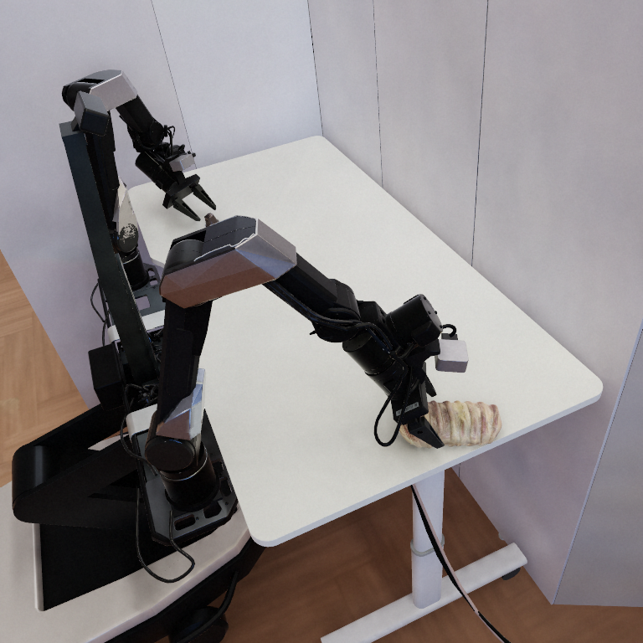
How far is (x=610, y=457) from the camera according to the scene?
1031 millimetres

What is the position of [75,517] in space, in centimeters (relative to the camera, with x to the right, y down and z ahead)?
(-53.2, 42.5, 127.9)

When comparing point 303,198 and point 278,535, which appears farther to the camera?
point 303,198

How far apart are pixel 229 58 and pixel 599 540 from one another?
1.45 m

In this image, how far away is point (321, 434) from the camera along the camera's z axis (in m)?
0.93

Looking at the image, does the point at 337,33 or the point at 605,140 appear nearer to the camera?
the point at 605,140

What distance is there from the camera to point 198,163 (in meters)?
1.71

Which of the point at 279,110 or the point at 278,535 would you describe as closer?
the point at 278,535

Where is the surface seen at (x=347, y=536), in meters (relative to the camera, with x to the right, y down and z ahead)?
(0.072, 0.584, 1.608)

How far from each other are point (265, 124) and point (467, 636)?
1444 millimetres

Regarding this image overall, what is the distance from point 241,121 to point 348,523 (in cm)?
117.1

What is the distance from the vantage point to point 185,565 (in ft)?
4.33

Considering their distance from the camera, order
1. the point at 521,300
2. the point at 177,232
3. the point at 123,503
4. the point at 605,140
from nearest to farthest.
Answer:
the point at 605,140 → the point at 521,300 → the point at 123,503 → the point at 177,232

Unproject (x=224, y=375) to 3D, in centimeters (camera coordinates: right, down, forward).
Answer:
(-17.2, 9.6, 105.2)

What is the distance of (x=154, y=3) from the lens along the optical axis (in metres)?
1.44

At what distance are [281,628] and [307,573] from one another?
148mm

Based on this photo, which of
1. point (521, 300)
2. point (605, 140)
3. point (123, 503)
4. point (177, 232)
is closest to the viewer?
point (605, 140)

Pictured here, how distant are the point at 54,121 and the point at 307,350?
3.140ft

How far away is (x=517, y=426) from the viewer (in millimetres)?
898

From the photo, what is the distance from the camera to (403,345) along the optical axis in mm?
767

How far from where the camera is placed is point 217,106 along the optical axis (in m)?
1.64

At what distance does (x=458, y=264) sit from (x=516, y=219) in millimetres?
221

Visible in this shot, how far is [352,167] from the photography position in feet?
5.28
